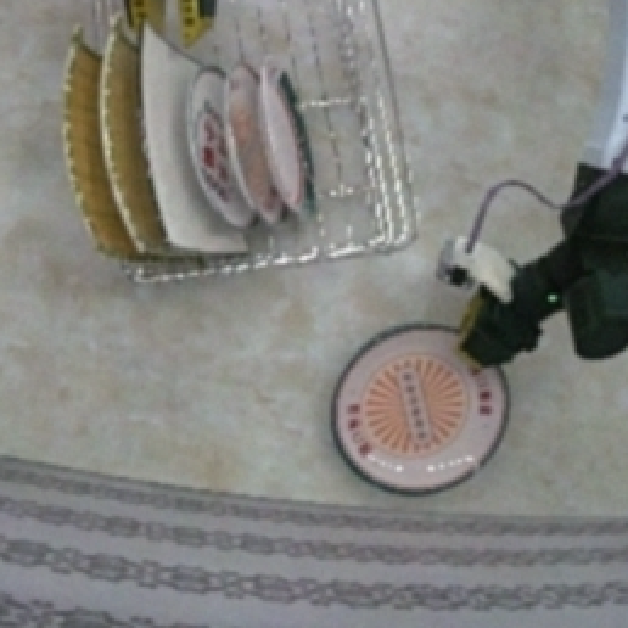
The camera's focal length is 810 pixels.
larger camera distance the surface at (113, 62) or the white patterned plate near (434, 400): The white patterned plate near (434, 400).
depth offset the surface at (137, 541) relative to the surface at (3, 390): -22.1 cm.
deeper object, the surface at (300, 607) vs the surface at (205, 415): The surface at (205, 415).
